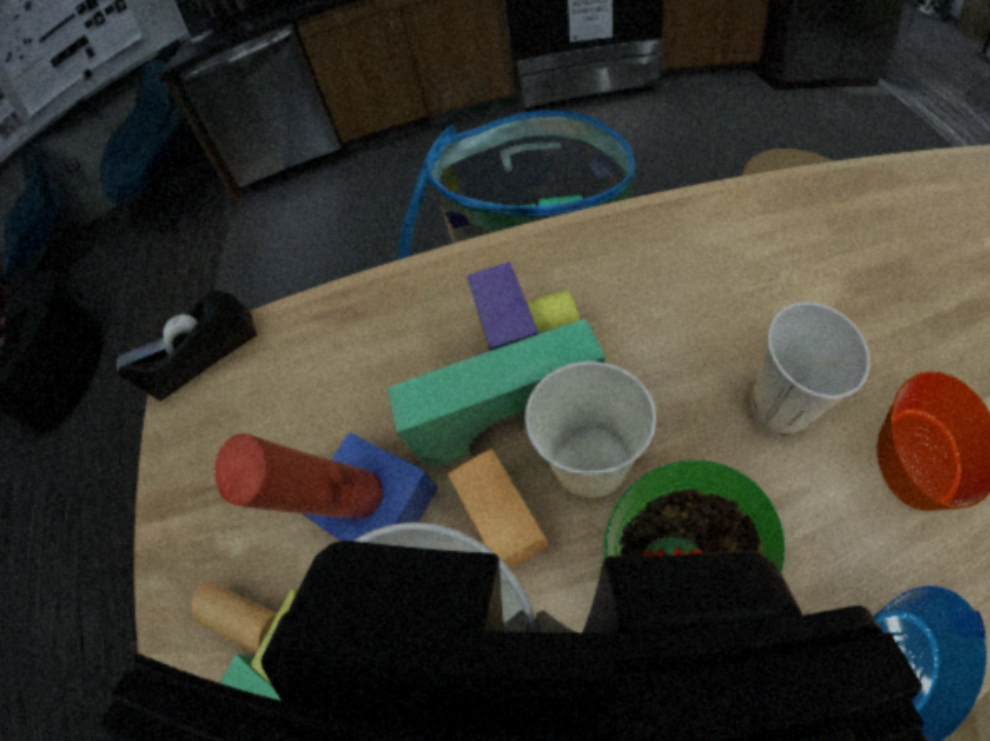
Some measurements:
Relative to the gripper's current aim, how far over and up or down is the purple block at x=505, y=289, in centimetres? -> Left 2.4 cm and up 4.4 cm.
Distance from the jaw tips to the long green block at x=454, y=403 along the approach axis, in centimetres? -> Approximately 19.6 cm.
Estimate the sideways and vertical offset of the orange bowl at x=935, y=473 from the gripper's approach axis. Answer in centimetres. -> Right 34.1 cm and down 8.2 cm.
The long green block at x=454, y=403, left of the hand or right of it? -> Left.
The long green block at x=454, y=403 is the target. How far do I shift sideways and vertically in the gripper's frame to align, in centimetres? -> Left 5.4 cm and down 1.7 cm.
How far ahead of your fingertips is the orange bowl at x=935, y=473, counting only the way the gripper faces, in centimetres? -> Approximately 16.9 cm.
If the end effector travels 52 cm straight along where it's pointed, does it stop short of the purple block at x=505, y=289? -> Nope.
